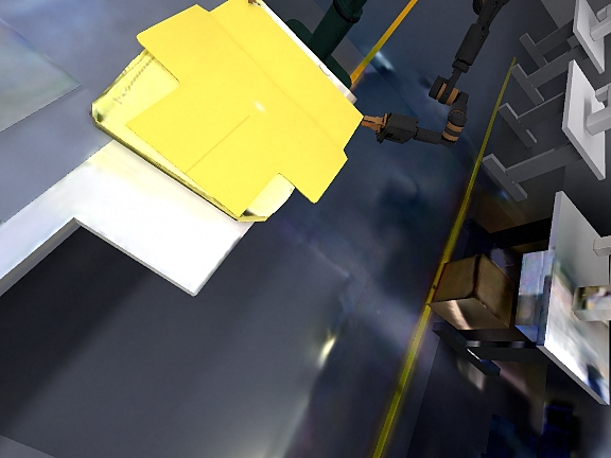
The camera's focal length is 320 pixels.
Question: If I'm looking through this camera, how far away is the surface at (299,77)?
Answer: 95.4 centimeters

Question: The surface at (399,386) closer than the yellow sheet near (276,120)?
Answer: no

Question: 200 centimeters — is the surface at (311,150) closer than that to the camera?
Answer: yes

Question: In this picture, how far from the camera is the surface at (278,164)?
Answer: 88.1 centimeters

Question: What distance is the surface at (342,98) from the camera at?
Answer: 98.7 centimeters

